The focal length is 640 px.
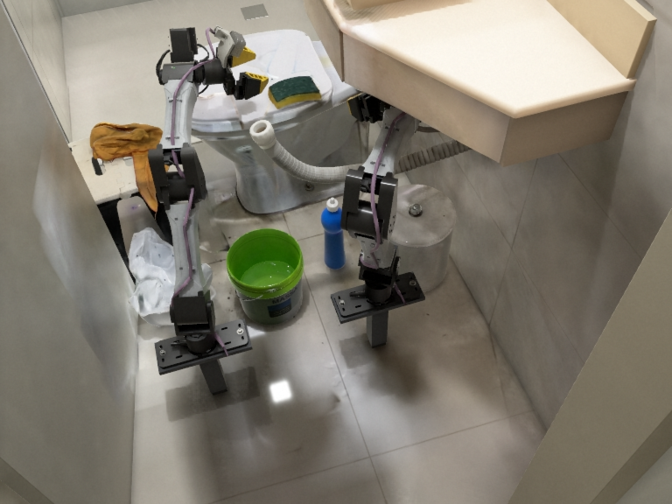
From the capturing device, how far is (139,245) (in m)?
1.67

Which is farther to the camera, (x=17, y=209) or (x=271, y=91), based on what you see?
(x=271, y=91)

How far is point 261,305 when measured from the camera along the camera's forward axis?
1.63 metres

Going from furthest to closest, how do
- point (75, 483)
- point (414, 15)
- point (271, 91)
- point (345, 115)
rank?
point (345, 115) > point (271, 91) > point (75, 483) > point (414, 15)

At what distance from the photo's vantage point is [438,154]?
1412mm

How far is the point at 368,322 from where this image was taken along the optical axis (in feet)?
5.23

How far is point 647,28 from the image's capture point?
0.84 metres

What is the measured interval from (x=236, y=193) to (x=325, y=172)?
2.103 ft

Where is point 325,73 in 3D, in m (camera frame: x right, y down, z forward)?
(-0.029, -0.474, 1.693)

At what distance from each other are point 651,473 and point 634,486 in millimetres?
51

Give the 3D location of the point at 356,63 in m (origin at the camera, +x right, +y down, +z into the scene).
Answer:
(0.034, -0.311, 1.055)

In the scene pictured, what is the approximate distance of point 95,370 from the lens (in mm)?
1331

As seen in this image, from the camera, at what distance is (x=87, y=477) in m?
1.19

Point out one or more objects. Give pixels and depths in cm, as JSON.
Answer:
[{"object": "blue cleaner bottle", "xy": [339, 255], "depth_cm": 176.9}, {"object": "white corrugated drain hose", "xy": [298, 170], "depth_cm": 141.2}]

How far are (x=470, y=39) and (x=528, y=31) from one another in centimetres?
9.4

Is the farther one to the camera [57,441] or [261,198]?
[261,198]

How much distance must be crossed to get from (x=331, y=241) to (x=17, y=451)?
3.141 ft

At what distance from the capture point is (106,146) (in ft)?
5.42
